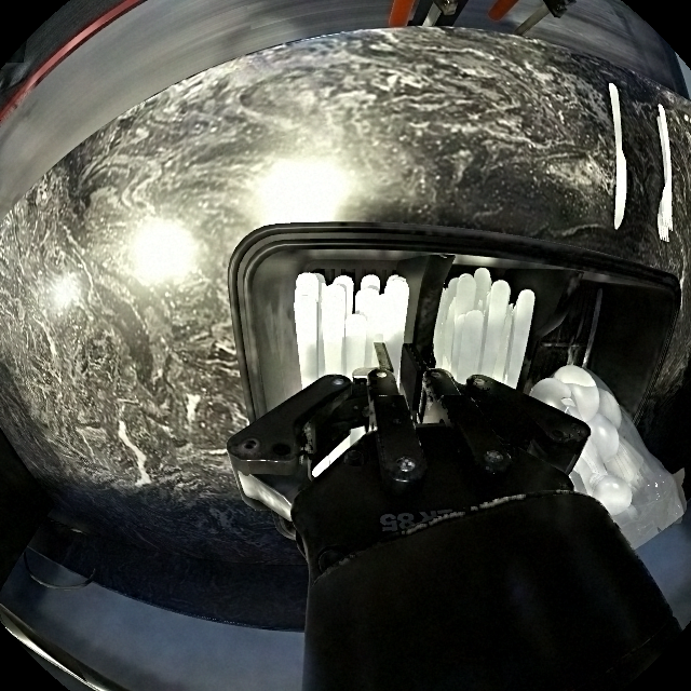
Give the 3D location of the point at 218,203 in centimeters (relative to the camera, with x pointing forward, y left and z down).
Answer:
(18.5, 8.9, -10.0)

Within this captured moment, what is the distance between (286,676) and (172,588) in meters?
0.241

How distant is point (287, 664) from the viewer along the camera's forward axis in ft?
0.782

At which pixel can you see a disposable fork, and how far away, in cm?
[666, 218], 16.2 cm

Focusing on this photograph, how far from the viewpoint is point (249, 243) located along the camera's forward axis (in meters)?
0.123

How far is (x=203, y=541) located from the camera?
36.4cm

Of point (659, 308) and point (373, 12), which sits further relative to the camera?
point (373, 12)

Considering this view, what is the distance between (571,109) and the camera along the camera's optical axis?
14.4 cm

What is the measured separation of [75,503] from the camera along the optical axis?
36.9cm

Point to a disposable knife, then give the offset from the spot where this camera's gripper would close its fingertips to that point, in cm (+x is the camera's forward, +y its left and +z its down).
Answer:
(395,319), offset (-1.2, 0.0, -2.2)

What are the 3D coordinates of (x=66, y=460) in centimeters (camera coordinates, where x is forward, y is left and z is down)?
(31.2, 44.0, 18.1)

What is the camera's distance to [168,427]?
10.51 inches

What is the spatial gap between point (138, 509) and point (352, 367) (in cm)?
42.2

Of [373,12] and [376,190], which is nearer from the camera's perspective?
[376,190]

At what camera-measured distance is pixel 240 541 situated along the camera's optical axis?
0.355 m

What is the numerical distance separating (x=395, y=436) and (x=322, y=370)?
0.123m

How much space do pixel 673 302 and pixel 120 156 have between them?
441 mm

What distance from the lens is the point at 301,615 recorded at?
0.298 m

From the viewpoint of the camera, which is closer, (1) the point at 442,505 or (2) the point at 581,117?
(1) the point at 442,505
